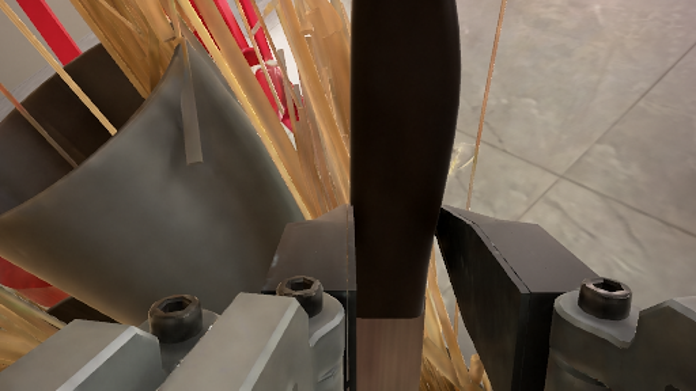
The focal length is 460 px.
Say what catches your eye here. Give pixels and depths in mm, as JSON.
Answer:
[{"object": "sticks", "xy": [313, 128], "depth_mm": 145}, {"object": "thin pale wooden stick", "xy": [25, 29], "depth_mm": 195}]

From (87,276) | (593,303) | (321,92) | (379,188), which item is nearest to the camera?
(593,303)

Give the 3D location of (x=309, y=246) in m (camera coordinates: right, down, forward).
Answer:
(-0.006, 0.008, 0.073)

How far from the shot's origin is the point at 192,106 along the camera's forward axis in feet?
0.502

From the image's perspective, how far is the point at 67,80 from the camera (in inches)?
8.23

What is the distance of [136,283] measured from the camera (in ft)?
0.546

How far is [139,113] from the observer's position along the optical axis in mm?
142

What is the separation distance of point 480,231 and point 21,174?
212 mm

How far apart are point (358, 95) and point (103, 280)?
0.408 ft

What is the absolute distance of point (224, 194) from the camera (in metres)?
0.171

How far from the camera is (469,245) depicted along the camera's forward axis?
0.084m

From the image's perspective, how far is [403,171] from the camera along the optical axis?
102 mm

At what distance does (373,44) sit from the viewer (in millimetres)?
86

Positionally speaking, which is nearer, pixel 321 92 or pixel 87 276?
pixel 321 92

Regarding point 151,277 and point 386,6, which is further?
point 151,277

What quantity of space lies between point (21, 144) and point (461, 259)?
0.210 meters

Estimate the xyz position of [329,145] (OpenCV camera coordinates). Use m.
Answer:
(-0.006, -0.016, 0.147)

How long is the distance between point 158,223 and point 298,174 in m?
0.052
